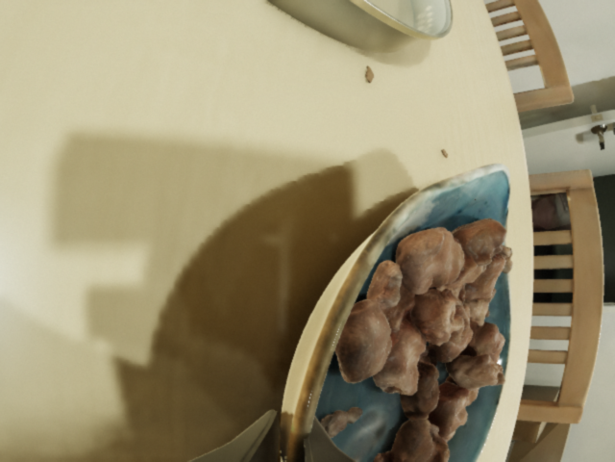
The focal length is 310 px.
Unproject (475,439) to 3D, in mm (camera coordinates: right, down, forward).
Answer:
(109, 135, 150)

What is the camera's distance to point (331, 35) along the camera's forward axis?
5.23 inches

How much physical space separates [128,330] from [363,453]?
10.8cm

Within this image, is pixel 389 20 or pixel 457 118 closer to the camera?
pixel 389 20

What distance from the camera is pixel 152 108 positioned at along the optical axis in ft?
0.28

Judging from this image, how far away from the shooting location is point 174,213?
0.09m

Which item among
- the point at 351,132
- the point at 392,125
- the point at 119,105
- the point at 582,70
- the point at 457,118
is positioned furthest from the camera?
the point at 582,70

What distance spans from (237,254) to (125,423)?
0.07m

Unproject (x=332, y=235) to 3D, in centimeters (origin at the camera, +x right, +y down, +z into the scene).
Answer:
(1.0, 0.2, 12.6)

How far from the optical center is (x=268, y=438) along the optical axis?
0.219ft

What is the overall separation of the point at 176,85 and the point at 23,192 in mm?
59

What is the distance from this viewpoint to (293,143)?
0.12 metres

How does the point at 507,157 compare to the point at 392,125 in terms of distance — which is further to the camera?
the point at 507,157

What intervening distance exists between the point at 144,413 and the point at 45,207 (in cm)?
6.7

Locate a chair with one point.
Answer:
[583,255]

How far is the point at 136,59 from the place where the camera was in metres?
0.08

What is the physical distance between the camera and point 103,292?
0.07 meters

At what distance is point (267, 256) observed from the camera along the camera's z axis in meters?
0.11
